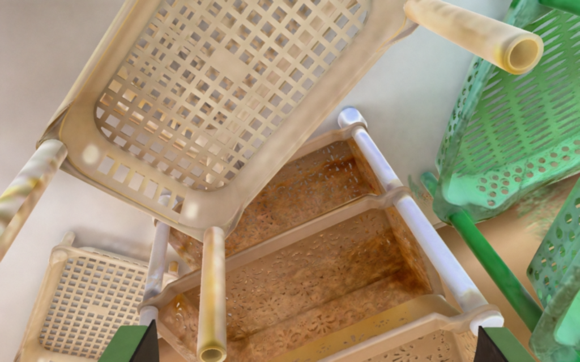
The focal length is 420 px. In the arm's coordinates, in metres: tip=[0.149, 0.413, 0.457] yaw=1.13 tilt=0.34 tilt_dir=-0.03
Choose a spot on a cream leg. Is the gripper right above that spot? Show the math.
Cream leg: pixel (516, 55)
Going straight down, the gripper lands at: (241, 21)
Gap right in the picture ≈ 0.128 m
Gap up in the picture ≈ 0.037 m (measured parallel to the ground, though from here the point appears below the landing spot)
Picture right, in the arm's axes = (cos(yaw), sin(yaw)) = (cos(1.13), sin(1.13)) = (0.427, 0.904)
Picture up, in the arm's axes = (-sin(yaw), cos(yaw)) = (-0.904, 0.427)
Move = gap right × picture right + gap up × picture up = 0.128 × (0.427, 0.904) + 0.037 × (-0.904, 0.427) = (0.021, 0.132) m
Target = tip + move = (0.149, 0.413) + (0.021, 0.132) = (0.170, 0.545) m
Length of the move = √(0.021² + 0.132²) = 0.134 m
Lined up (within 0.02 m)? 0.134 ≥ 0.02, so no
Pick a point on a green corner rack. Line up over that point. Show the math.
Green corner rack: pixel (563, 337)
Going straight down, the gripper lands at: (241, 21)
Gap right in the picture ≈ 0.257 m
Gap up in the picture ≈ -0.219 m
Picture right, in the arm's axes = (cos(yaw), sin(yaw)) = (cos(1.13), sin(1.13)) = (0.427, 0.904)
Picture up, in the arm's axes = (-sin(yaw), cos(yaw)) = (-0.904, 0.427)
Move = gap right × picture right + gap up × picture up = 0.257 × (0.427, 0.904) + (-0.219) × (-0.904, 0.427) = (0.308, 0.139) m
Target = tip + move = (0.149, 0.413) + (0.308, 0.139) = (0.457, 0.552) m
Length of the move = √(0.308² + 0.139²) = 0.338 m
Lined up before moving (within 0.02 m)? 0.338 ≥ 0.02, so no
